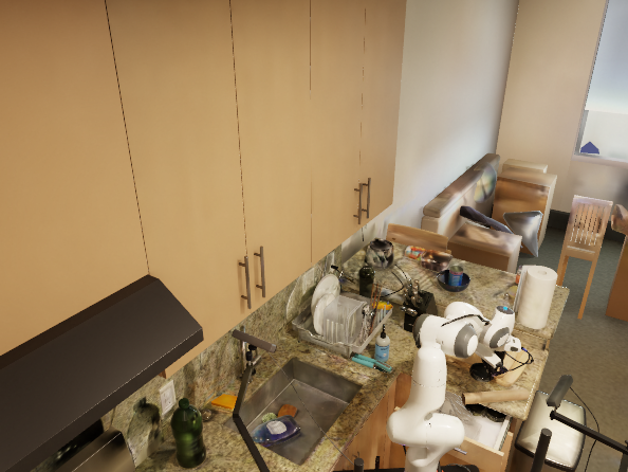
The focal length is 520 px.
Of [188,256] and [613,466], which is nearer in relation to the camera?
[188,256]

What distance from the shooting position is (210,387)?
7.376 ft

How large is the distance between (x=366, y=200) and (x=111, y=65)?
148.3cm

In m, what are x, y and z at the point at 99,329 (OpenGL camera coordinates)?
(-0.489, -0.214, -1.190)

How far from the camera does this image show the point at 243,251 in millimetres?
1705

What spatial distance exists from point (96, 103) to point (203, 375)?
53.95 inches

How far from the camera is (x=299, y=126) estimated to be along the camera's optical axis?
5.930 feet

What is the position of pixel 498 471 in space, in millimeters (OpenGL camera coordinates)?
(743, -946, -2097)

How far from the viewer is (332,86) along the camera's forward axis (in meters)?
1.93

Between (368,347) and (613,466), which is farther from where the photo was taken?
(613,466)

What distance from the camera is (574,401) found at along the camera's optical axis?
134.77 inches

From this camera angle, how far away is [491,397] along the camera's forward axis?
2.23 m

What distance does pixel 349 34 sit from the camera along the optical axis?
6.371 ft

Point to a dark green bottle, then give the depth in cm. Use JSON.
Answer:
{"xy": [181, 430], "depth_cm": 186.8}

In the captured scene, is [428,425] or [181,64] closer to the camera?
[181,64]

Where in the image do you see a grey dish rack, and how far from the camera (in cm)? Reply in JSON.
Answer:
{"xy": [300, 322], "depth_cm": 269.0}

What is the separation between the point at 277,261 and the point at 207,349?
0.56 metres

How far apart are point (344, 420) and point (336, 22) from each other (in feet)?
5.12

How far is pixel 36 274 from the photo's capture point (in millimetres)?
1100

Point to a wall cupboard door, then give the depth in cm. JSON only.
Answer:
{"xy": [379, 2], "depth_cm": 207.7}
